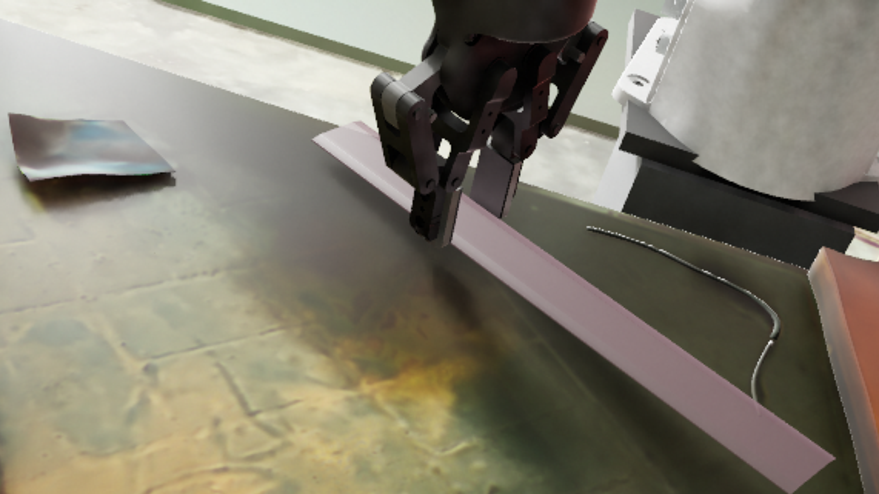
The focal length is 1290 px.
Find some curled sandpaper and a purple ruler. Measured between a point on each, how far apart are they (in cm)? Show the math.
Curled sandpaper: at (53, 157), depth ≈ 61.6 cm
Purple ruler: at (728, 422), depth ≈ 56.8 cm
Gap across the image ≈ 33.5 cm
Depth gap = 61.6 - 56.8 = 4.8 cm
Straight-line distance = √(gap across the image² + depth gap²) = √(33.5² + 4.8²) = 33.8 cm
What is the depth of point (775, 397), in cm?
63.5
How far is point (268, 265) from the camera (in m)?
0.606
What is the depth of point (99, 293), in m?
0.558
